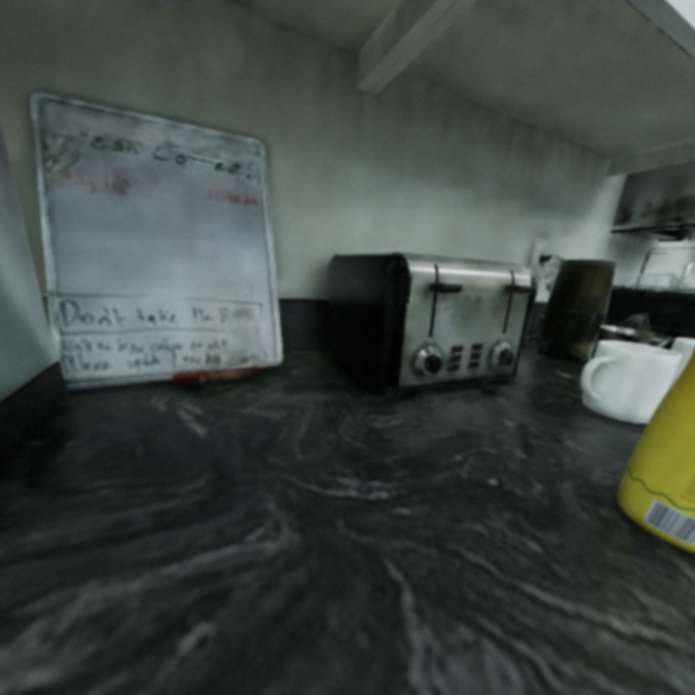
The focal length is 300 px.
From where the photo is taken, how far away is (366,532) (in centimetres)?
19.0

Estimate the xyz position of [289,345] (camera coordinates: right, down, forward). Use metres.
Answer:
(-0.112, -0.002, 0.565)

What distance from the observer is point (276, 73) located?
465 mm

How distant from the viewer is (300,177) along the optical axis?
517 millimetres

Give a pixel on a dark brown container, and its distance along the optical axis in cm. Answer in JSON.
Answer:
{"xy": [567, 339], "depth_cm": 63.6}

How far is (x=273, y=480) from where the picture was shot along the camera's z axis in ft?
0.759

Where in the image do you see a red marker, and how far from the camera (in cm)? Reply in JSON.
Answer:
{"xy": [220, 376], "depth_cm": 41.0}

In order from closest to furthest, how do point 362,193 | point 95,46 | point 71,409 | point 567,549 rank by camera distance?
point 567,549 < point 71,409 < point 95,46 < point 362,193

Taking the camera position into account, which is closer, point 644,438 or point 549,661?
point 549,661

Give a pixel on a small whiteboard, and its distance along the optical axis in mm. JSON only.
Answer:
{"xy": [122, 257], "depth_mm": 383}

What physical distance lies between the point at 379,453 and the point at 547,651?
16.0 centimetres

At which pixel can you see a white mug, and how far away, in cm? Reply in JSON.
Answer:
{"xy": [603, 379], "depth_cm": 37.9}

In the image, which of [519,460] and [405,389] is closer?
[519,460]

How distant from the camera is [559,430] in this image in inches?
13.35

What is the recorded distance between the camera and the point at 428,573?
166 millimetres

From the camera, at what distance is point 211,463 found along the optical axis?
0.809 feet

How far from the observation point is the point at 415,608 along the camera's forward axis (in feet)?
0.486

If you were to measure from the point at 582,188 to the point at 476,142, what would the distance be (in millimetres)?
415

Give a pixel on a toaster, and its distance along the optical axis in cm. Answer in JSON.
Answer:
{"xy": [483, 315], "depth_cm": 42.3}

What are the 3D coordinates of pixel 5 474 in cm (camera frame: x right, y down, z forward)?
(-25.8, 9.6, 21.9)

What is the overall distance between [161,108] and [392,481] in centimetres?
56.0

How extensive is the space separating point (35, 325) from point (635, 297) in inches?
45.47
